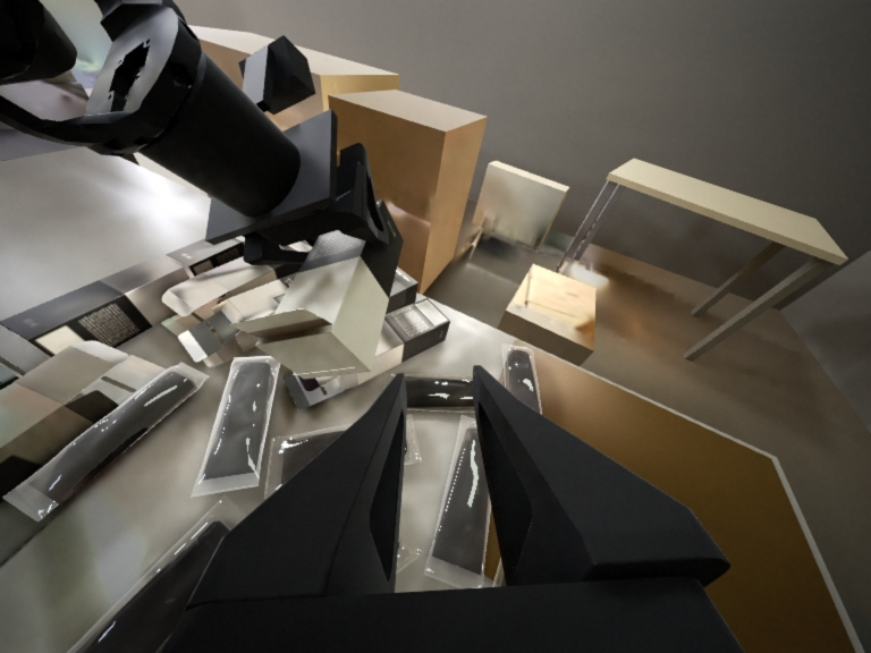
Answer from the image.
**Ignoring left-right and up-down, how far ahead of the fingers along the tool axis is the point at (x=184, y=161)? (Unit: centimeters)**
7.1cm

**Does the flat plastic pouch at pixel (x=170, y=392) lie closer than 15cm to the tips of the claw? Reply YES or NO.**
NO

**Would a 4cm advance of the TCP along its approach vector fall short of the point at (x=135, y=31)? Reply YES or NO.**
YES

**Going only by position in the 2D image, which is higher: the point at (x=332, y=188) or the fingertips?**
the point at (x=332, y=188)

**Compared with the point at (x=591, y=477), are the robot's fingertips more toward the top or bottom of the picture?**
top

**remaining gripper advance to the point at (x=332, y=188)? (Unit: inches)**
3.7in

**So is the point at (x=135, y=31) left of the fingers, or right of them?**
left

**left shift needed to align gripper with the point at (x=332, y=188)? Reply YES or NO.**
YES

